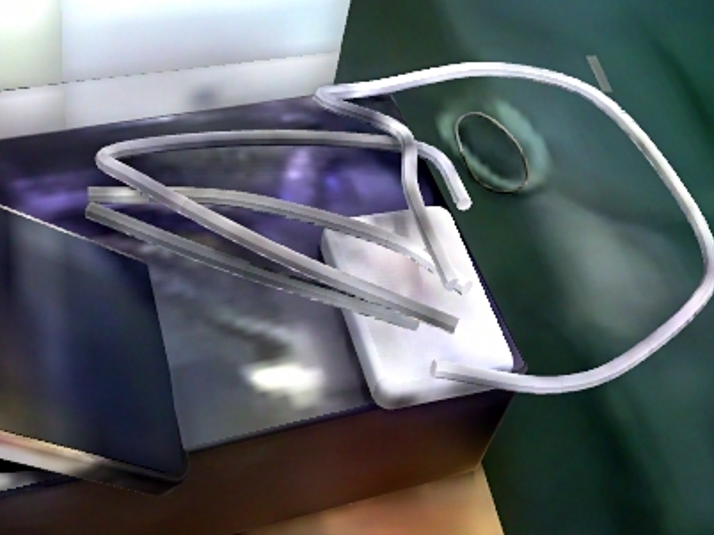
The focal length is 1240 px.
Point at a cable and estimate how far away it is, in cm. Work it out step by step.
Pixel: (318, 288)
Endpoints: (85, 211), (417, 328)
Size in pixels = √((417 - 85)² + (328 - 211)²) = 352 px
True size ≈ 9.6 cm
Distance = focal length · true size / size in pixels = 1240 · 9.6 / 352 = 33.8 cm
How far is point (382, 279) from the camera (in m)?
0.345
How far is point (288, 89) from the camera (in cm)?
45.5
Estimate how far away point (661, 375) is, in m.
0.445
